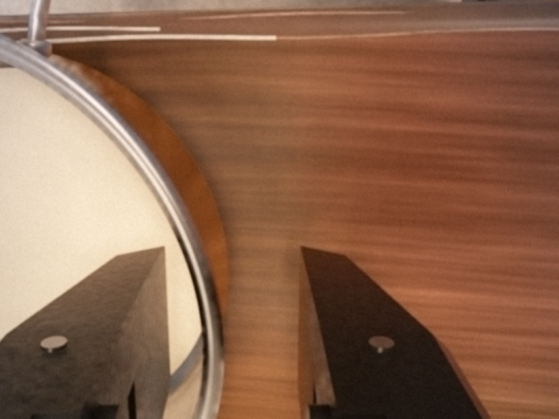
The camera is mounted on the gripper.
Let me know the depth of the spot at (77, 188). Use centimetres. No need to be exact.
13
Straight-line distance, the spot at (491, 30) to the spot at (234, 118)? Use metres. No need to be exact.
0.05
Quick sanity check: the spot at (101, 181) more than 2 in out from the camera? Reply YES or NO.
YES
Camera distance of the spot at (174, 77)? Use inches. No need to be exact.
5
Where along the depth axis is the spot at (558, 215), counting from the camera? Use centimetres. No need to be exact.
12
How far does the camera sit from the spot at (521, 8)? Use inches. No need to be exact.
4
